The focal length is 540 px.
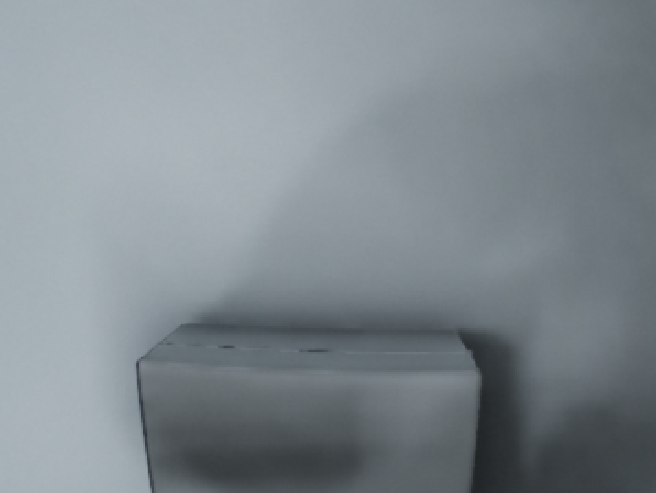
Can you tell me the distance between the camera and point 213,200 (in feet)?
0.46

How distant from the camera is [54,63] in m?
0.14

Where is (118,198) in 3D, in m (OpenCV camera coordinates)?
(-0.058, -0.013, 0.141)

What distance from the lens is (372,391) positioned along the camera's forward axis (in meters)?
0.11

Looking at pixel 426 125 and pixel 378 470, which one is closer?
pixel 378 470

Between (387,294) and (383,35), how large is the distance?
67 mm

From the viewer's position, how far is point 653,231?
13.3cm

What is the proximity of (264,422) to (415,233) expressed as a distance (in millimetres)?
60

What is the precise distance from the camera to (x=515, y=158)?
133mm

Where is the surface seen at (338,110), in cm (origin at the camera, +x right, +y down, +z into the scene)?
(0.2, -3.4, 13.5)

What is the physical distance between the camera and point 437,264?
0.452 feet

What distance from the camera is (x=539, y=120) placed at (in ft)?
0.43

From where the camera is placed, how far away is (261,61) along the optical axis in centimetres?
13.4

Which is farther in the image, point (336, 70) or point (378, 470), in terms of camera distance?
point (336, 70)

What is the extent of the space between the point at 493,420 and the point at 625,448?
0.152ft

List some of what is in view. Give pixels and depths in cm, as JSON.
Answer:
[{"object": "small white box", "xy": [382, 448], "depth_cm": 10.9}]

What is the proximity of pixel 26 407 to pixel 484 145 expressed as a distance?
15.9 cm
